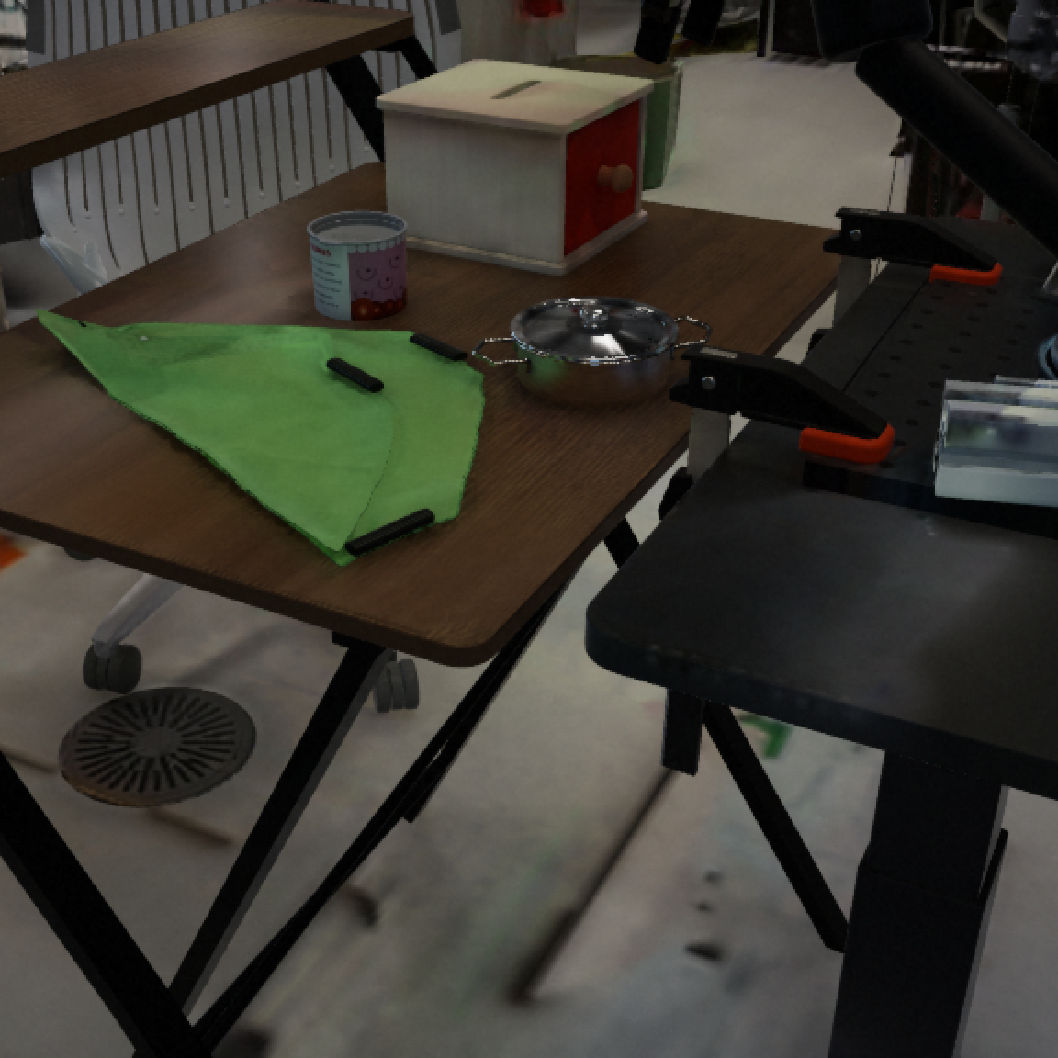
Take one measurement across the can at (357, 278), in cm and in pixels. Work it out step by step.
Actual span: about 6.1 cm
Edges: (312, 280), (405, 276)
Span in the image = sqrt((405 - 312)^2 + (280 - 276)^2) = 93 px
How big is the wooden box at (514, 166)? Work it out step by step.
Actual span: about 19.9 cm
Edges: (384, 151), (642, 182)
Span in the image = sqrt((642 - 384)^2 + (182 - 151)^2) = 260 px
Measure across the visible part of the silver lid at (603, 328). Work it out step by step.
Actual span: about 9.7 cm
Edges: (511, 328), (677, 328)
Span in the image = 677 - 511 = 166 px
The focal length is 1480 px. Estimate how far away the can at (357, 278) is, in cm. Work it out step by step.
Distance from the camera = focal length * actual span / span in the image = 1480 * 6.1 / 93 = 97.1 cm
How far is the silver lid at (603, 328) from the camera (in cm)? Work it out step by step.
Distance from the camera = focal length * actual span / span in the image = 1480 * 9.7 / 166 = 86.5 cm
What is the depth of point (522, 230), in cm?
104.3
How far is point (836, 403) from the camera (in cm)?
66.7
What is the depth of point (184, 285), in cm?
103.0
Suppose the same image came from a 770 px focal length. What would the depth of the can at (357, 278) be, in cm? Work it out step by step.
Distance from the camera = focal length * actual span / span in the image = 770 * 6.1 / 93 = 50.5 cm
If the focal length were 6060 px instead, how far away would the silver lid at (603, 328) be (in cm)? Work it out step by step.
Distance from the camera = focal length * actual span / span in the image = 6060 * 9.7 / 166 = 354.1 cm
